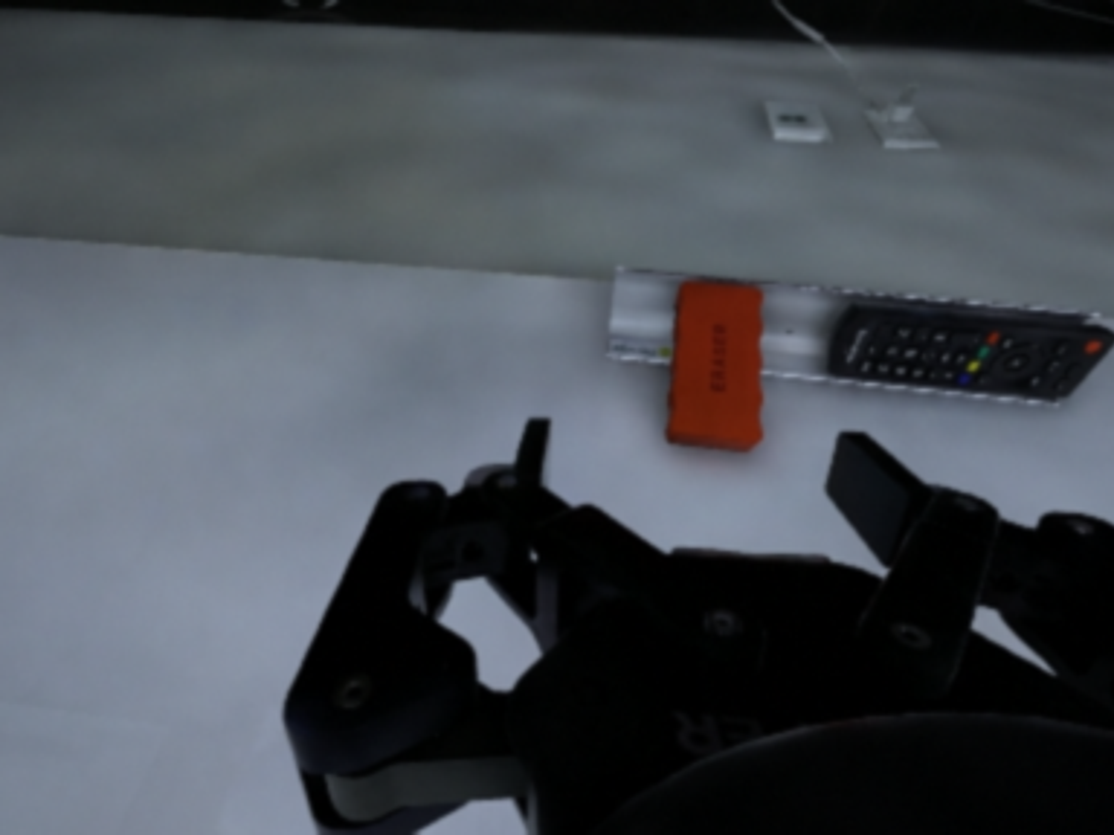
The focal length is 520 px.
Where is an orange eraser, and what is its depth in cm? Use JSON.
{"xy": [720, 346], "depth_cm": 33.0}
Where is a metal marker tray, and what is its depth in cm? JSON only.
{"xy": [790, 337], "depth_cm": 38.0}
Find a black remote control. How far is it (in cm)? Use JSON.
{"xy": [1022, 346], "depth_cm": 32.8}
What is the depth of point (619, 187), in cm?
59.4
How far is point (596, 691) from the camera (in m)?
0.070
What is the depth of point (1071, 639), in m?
0.107
